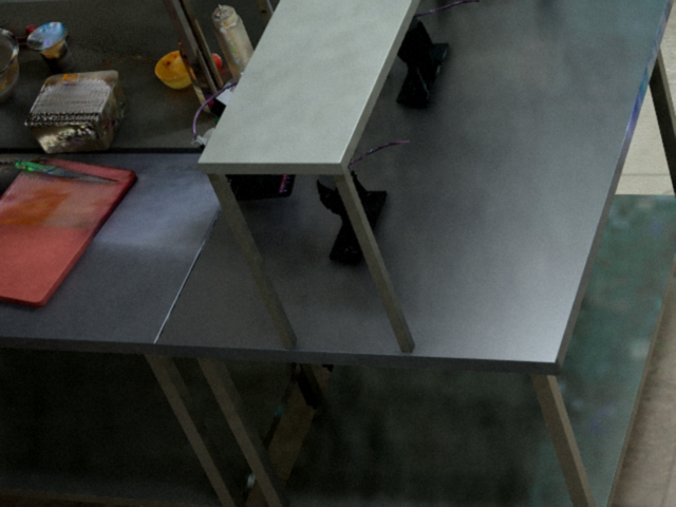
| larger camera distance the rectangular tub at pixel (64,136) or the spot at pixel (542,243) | rectangular tub at pixel (64,136) |
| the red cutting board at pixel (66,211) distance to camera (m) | 4.7 |
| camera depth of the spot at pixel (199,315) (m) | 4.3 |
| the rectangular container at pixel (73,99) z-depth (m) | 4.8 |
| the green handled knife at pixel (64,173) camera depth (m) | 4.8 |
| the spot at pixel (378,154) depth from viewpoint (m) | 4.5 |
